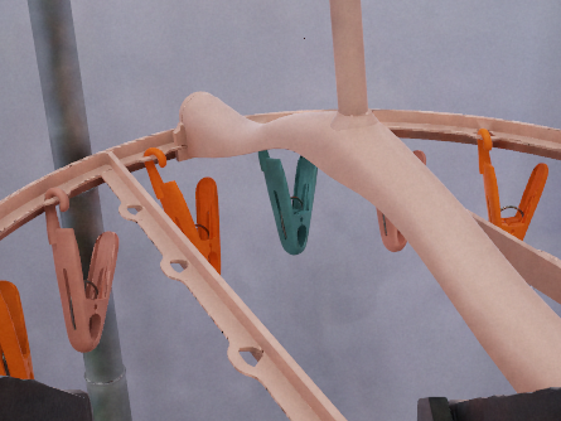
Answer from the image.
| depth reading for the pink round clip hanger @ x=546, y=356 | 8.2 inches. |
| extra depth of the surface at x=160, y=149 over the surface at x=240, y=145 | 2.6 inches. |
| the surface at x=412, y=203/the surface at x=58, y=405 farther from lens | The surface at x=412, y=203. |
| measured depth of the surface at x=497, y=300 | 8.8 inches. |
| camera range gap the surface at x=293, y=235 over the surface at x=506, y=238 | 6.2 inches. |
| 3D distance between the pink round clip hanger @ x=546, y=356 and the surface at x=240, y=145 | 7.6 inches. |
